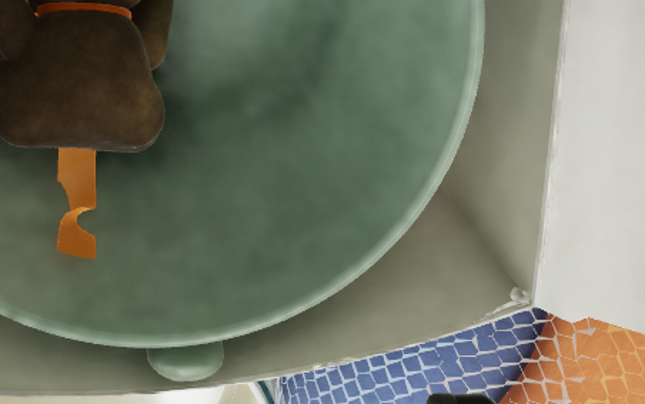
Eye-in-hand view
[INFO] the brown plush toy @ column 44, row 79 distance from the spot at pixel column 440, row 331: 4 inches
[INFO] the spot at pixel column 558, row 32 or the spot at pixel column 386, row 32 nearer camera: the spot at pixel column 558, row 32
[INFO] the spot at pixel column 604, row 140 observed depth: 7 inches
